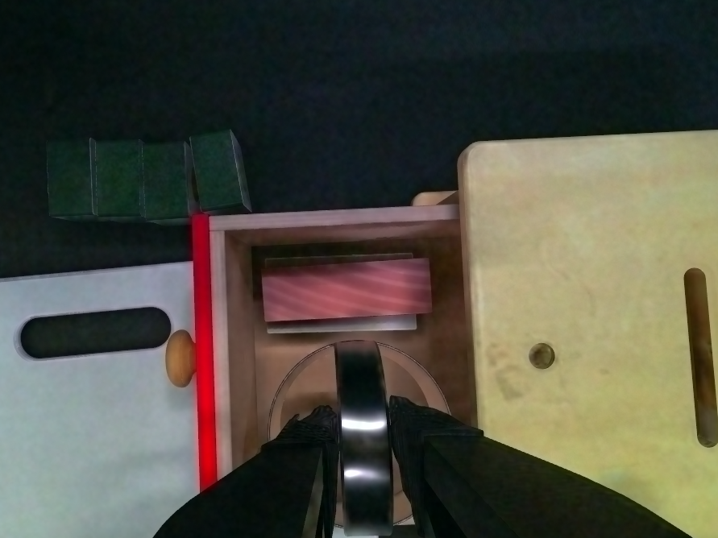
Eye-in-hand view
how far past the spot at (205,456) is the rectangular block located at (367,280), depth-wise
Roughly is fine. about 6 centimeters
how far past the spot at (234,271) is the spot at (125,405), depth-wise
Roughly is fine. about 6 centimeters
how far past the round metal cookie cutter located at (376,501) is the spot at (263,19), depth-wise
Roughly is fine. about 17 centimeters
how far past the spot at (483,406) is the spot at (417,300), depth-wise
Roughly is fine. about 6 centimeters
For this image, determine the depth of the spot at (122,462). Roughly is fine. about 28 centimeters
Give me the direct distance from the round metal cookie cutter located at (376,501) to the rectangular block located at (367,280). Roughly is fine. about 13 centimeters
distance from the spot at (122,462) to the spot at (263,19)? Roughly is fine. about 25 centimeters
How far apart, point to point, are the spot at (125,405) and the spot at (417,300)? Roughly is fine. about 16 centimeters
